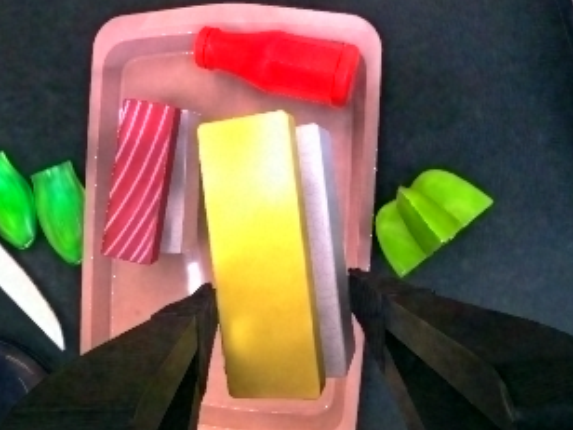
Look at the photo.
> I want to know how far point (224,84) is from the camera.
Options: 3.6 inches | 9.7 inches | 5.9 inches
9.7 inches
> Say whether point (307,183) is located less than 10 inches from the camera that shot this.
Options: Yes | No
Yes
> How far back from the lens is the toy omelette slice near (278,363)?
Options: 2.8 inches | 5.1 inches
5.1 inches
> What depth does the camera see point (66,30) at?
Options: 6.4 inches | 10.3 inches | 26.0 inches | 16.3 inches
10.3 inches
